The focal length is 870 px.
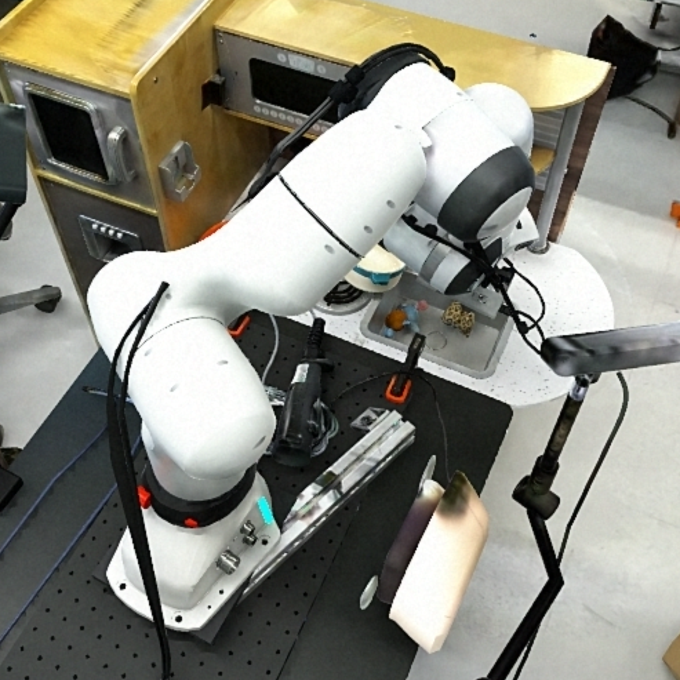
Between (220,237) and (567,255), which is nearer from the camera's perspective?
(220,237)

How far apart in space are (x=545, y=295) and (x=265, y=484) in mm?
745

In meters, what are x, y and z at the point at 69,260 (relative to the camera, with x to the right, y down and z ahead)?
(-0.553, -0.163, 1.755)

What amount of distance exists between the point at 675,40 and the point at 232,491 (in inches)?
105.15

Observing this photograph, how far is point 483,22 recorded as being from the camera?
3.043 m

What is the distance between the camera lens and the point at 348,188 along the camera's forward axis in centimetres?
73.7

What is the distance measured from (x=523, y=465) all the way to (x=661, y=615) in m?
0.418

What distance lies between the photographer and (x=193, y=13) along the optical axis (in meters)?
1.360

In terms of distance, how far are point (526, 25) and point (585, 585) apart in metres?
1.994

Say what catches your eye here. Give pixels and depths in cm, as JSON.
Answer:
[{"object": "toy appliance door", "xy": [72, 135], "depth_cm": 141.7}, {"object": "black handheld cylinder", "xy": [290, 431], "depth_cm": 113.8}]

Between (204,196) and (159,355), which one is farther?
(204,196)

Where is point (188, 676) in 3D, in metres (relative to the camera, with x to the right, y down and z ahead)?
(-0.177, 0.391, 1.025)

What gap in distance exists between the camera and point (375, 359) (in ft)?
4.249

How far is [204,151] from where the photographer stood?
1.543 metres

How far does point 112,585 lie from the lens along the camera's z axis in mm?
1033

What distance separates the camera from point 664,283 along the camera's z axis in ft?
7.757

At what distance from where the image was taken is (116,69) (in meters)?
1.304
